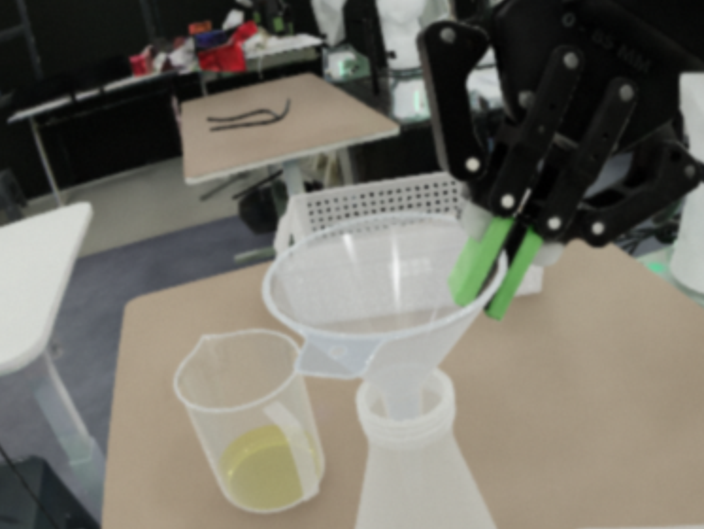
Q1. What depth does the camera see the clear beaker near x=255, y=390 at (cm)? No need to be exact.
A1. 48

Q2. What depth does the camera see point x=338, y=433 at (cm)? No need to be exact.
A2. 50

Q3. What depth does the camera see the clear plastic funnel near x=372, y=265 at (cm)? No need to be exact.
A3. 29

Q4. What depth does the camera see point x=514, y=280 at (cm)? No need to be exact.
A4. 24

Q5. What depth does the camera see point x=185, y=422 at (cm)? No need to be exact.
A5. 54

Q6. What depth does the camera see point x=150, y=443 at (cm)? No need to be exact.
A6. 52

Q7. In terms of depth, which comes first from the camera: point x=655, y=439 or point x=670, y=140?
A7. point x=670, y=140

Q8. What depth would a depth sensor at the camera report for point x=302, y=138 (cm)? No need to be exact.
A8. 169

